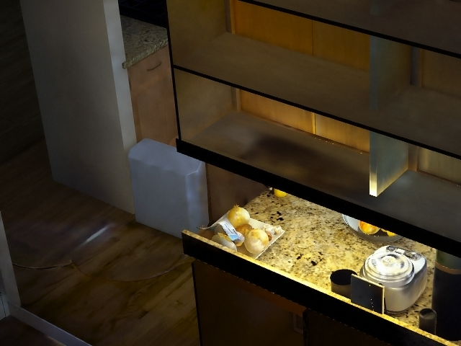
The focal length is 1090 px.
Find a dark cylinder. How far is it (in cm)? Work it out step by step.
Position in the image: (428, 322)
Opposite edges: (418, 321), (436, 321)
Apparent size = 436 - 418 = 18 px
Actual size ≈ 5.7 cm
Depth = focal length · actual size / apparent size = 1090 · 5.7 / 18 = 345.2 cm
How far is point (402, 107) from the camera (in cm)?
338.5
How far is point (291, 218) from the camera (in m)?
4.358
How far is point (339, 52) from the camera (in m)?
3.655
